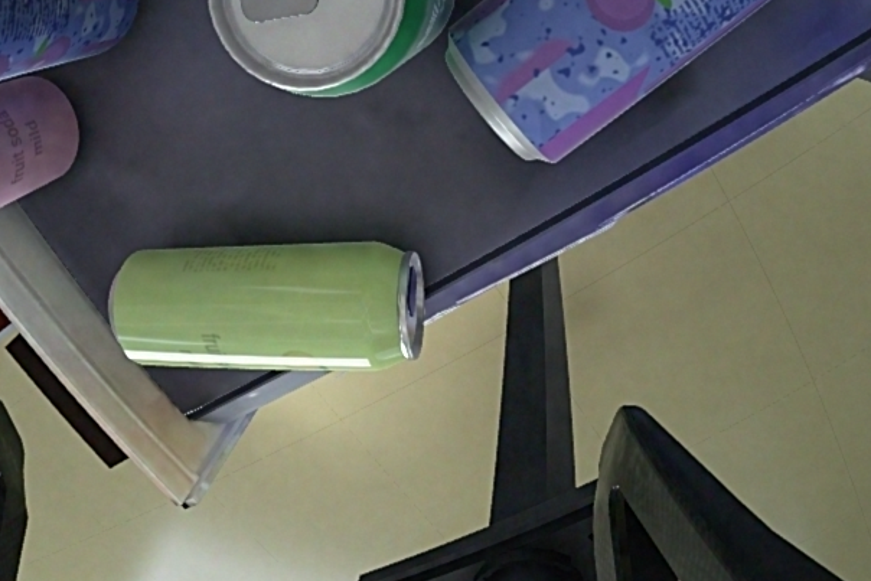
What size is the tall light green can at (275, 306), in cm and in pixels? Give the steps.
Physical span ≈ 14.7 cm
Endpoints: (108, 306), (423, 306)
Span in pixels = 423 − 108 = 315 px
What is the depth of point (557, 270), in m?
0.777
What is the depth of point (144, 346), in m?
0.316
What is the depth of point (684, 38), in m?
0.212
